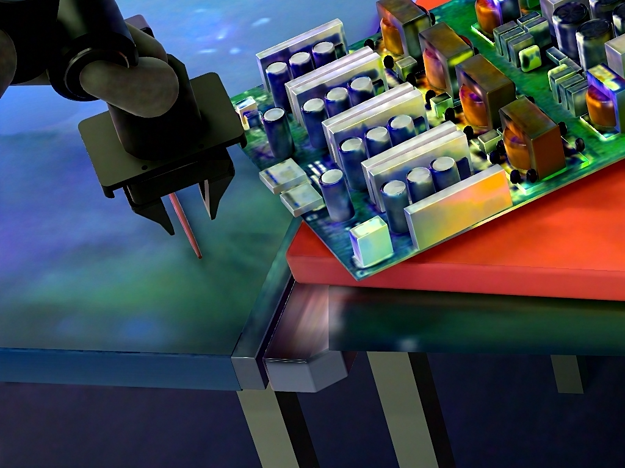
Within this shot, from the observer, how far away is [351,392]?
7.828ft

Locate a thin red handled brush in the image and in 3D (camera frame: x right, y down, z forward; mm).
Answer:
[187, 227], at (-90, -5, 1430)

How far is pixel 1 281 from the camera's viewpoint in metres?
1.441

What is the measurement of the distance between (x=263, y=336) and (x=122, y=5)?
1.631 feet

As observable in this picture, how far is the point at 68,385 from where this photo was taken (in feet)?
8.271

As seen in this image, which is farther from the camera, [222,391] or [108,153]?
[222,391]

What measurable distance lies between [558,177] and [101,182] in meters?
0.302

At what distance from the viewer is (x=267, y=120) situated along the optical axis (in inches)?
54.85

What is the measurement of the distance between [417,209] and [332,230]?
0.251 ft

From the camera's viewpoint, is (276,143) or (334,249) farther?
(276,143)

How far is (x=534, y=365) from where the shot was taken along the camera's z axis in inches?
92.46

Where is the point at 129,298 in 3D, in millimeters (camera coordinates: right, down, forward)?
(-128, 45, 1389)

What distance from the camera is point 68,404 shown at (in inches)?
98.05

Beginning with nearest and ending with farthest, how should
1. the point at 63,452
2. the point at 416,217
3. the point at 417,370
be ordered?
the point at 416,217 < the point at 417,370 < the point at 63,452

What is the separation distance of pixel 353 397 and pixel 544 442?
0.254 meters

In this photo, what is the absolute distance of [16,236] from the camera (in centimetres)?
148.2

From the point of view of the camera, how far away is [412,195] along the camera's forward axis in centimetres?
130.7

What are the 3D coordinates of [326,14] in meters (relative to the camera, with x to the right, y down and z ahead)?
(0.012, -0.180, 1.632)
